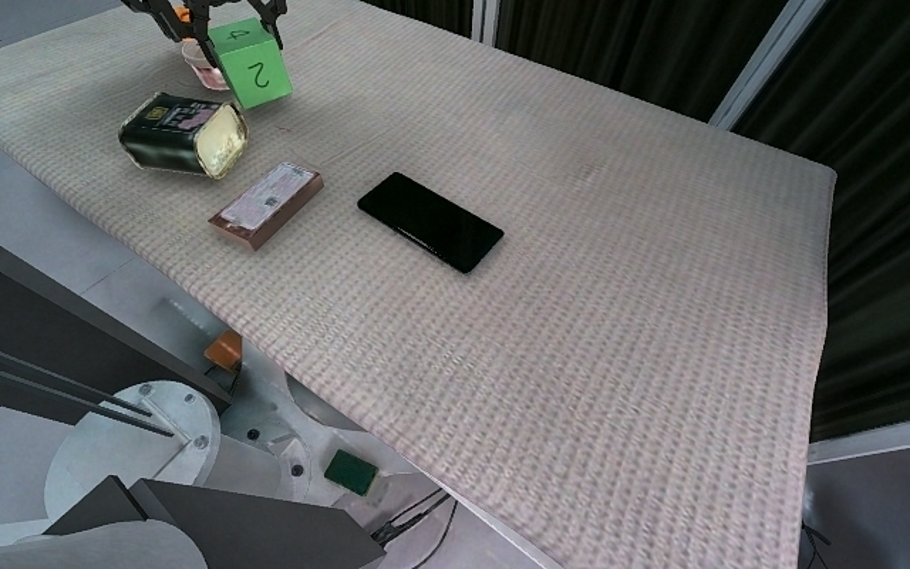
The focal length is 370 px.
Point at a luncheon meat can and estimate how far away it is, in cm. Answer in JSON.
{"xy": [204, 134], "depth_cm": 42.4}
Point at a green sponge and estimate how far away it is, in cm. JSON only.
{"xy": [356, 478], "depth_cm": 80.9}
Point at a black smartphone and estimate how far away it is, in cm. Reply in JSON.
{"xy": [395, 201], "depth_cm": 43.5}
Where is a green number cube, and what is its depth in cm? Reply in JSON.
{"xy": [252, 80], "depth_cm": 47.3}
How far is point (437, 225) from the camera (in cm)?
41.7
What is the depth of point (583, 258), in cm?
41.2
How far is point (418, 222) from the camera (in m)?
0.419
